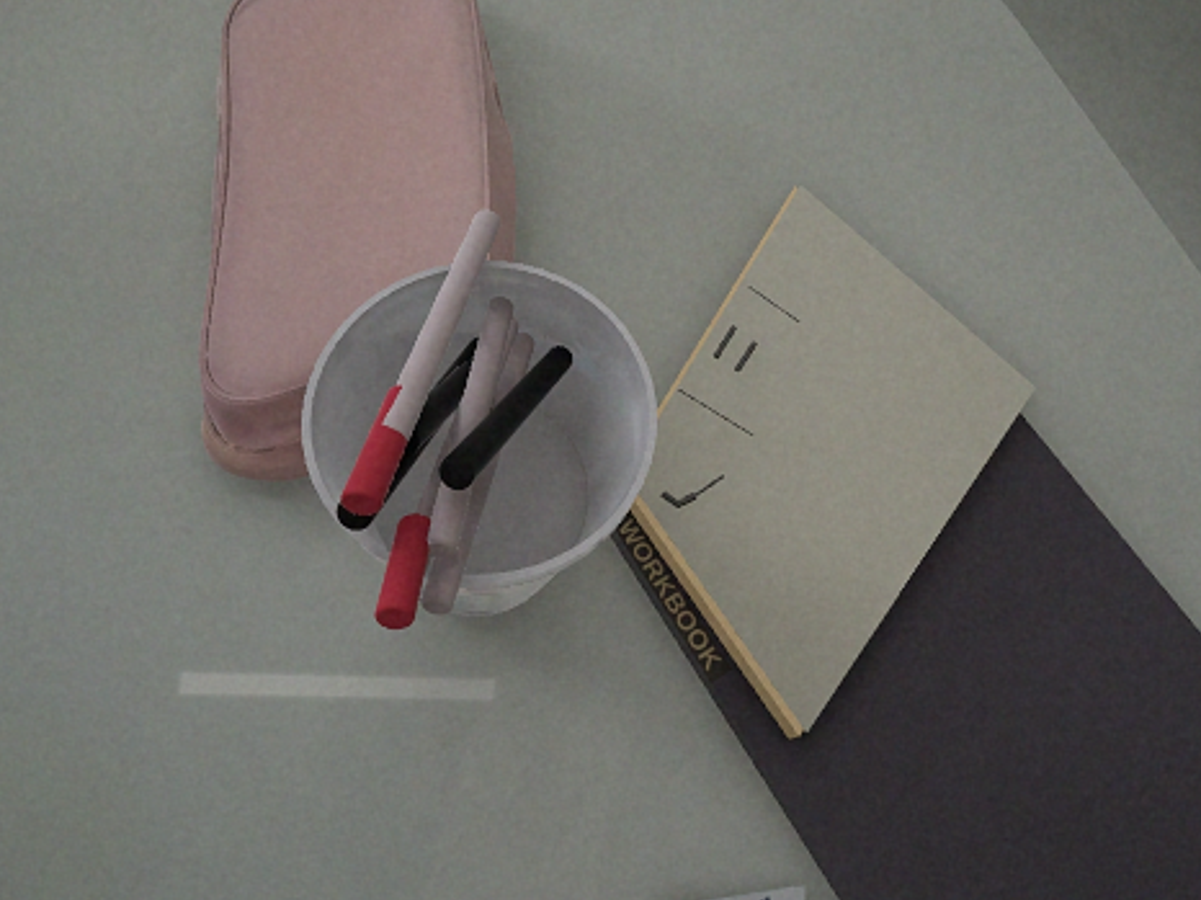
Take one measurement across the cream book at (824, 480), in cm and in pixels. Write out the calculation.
Actual size ≈ 11.9 cm
Endpoints: (675, 382), (927, 549)
Size in pixels = √((927 - 675)² + (549 - 382)²) = 302 px
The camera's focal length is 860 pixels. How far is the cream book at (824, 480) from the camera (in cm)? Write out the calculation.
Depth = focal length × actual size / size in pixels = 860 × 11.9 / 302 = 33.9 cm
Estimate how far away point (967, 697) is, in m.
0.325
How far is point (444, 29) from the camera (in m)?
0.374
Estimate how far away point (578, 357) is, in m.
0.256
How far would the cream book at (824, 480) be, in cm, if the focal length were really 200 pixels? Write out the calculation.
Depth = focal length × actual size / size in pixels = 200 × 11.9 / 302 = 7.9 cm
